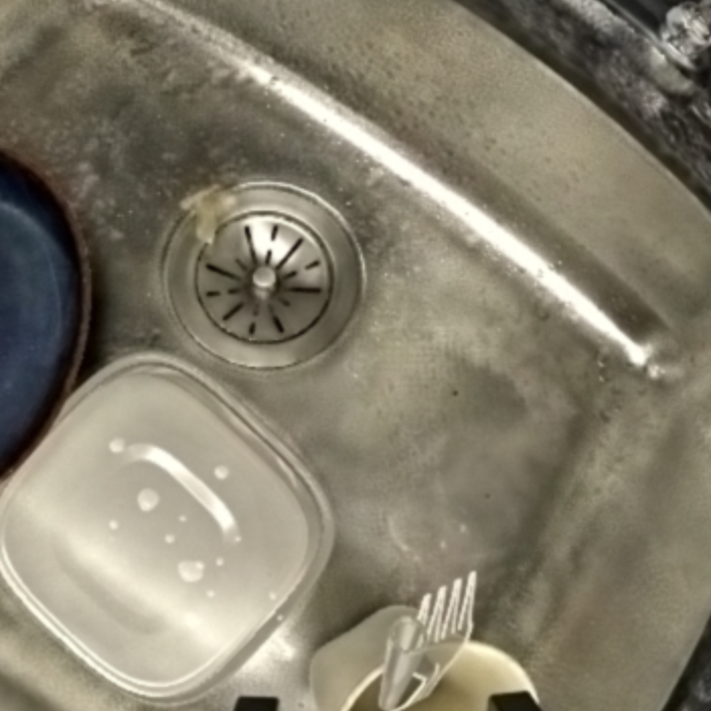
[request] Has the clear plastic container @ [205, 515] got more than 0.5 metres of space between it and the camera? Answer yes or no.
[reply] no
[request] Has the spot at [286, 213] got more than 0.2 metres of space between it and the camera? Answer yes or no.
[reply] yes
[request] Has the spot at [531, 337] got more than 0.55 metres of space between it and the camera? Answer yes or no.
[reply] no
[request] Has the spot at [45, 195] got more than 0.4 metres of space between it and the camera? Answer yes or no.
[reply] no
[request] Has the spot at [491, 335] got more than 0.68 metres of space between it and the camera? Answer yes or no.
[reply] no
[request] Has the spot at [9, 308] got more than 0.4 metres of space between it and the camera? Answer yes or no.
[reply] no
